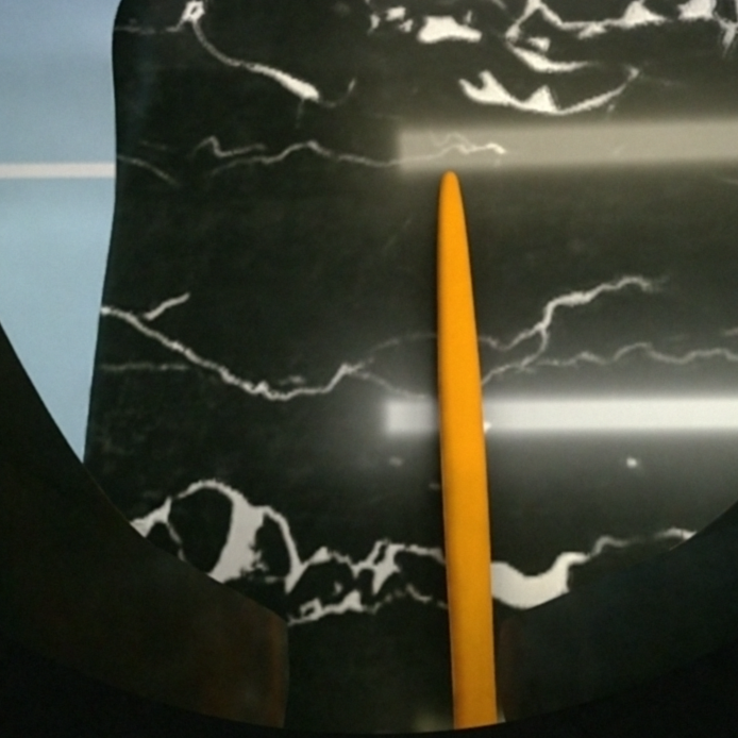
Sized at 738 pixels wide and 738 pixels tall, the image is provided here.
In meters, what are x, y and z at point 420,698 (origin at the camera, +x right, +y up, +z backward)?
(0.010, -0.062, -0.136)

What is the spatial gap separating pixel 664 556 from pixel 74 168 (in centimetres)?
15.3

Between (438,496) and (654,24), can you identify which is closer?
(438,496)

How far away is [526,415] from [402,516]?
33mm

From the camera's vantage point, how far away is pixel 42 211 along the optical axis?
0.163 m

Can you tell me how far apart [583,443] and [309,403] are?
56 mm

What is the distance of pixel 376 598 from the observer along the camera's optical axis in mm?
141

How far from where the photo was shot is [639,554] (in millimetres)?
140

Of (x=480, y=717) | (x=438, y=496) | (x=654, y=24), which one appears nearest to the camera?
(x=480, y=717)

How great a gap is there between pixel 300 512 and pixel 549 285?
0.231 feet

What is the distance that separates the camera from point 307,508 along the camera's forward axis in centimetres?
14.6

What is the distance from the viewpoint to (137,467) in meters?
0.150

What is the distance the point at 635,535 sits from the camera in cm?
14.1

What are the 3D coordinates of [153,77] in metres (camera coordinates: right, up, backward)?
(-0.051, 0.069, -0.171)

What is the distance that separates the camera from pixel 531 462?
14.5 cm

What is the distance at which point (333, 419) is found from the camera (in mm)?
150

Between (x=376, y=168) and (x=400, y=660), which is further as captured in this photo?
(x=376, y=168)

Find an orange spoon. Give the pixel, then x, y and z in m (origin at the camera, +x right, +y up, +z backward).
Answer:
(480, 698), at (0.019, -0.057, -0.125)
